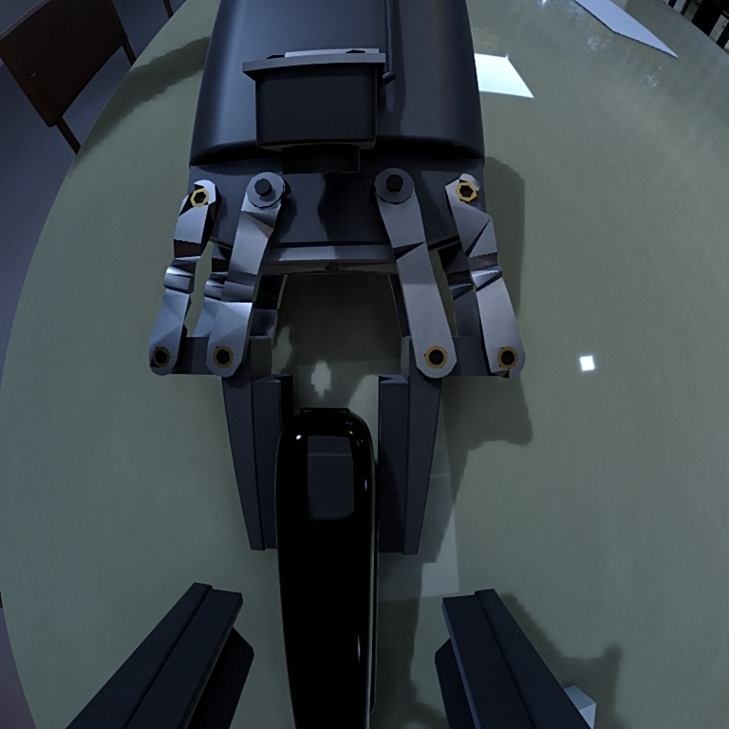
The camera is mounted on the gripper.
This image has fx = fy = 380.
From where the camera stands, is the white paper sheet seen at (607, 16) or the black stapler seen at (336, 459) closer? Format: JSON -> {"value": "black stapler"}
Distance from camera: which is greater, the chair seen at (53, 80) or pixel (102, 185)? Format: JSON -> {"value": "chair seen at (53, 80)"}
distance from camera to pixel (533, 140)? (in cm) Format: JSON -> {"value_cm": 19.0}
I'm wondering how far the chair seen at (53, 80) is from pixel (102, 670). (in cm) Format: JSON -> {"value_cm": 98.4}
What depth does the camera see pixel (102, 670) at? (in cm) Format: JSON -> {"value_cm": 10.4}
